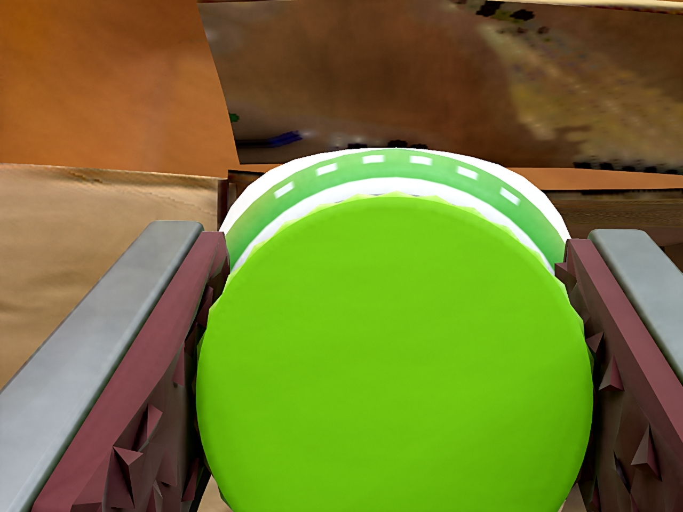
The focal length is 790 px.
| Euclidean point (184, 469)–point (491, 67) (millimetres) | 147 |
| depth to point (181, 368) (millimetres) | 57 |
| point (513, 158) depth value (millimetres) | 232 |
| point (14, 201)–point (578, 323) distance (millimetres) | 224 |
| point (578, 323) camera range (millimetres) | 58 |
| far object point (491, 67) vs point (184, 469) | point (491, 67) |
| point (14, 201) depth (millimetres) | 246 |
